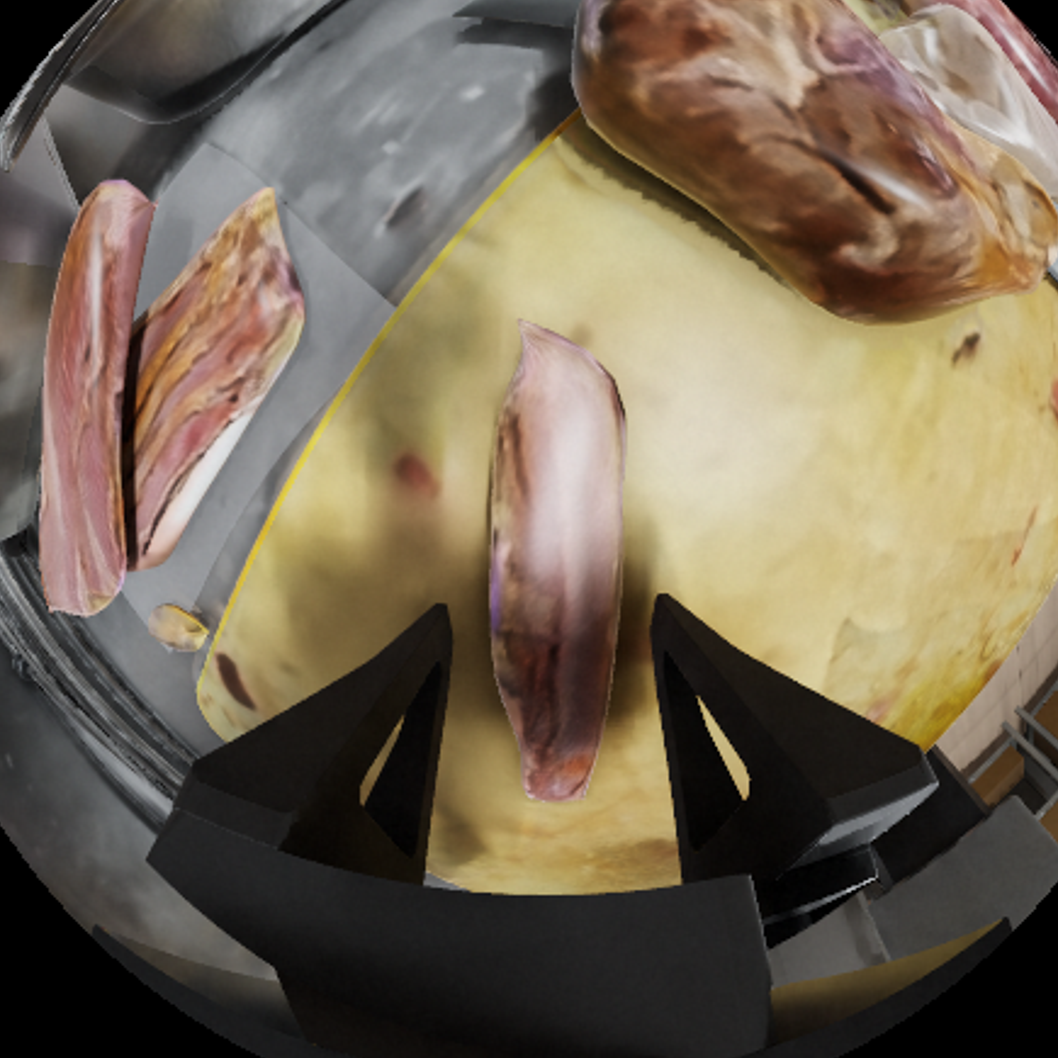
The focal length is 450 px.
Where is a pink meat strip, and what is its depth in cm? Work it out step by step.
Location: (548, 589)
Edge pixels: (491, 559), (622, 563)
Size in the image = √((622 - 491)² + (563 - 559)²) = 131 px
Real size ≈ 3.3 cm
Depth = focal length × real size / size in the image = 450 × 3.3 / 131 = 11.3 cm
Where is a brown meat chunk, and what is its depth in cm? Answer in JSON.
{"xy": [957, 217], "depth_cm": 5.5}
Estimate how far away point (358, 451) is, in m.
0.116
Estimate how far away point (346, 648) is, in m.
0.128
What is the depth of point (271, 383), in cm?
11.9
